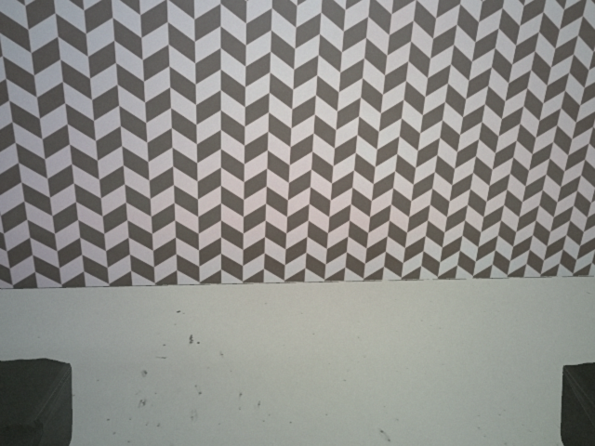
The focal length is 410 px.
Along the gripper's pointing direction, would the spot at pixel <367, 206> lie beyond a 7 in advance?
Yes
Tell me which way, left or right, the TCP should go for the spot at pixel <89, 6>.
Left.
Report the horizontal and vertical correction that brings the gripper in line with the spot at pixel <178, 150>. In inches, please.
Slide 5.1 in left and 3.8 in up.
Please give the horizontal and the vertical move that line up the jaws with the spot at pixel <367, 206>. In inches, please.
Adjust 3.2 in right and 1.4 in up.
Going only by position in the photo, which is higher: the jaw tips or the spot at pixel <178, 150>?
The spot at pixel <178, 150> is higher in the photo.
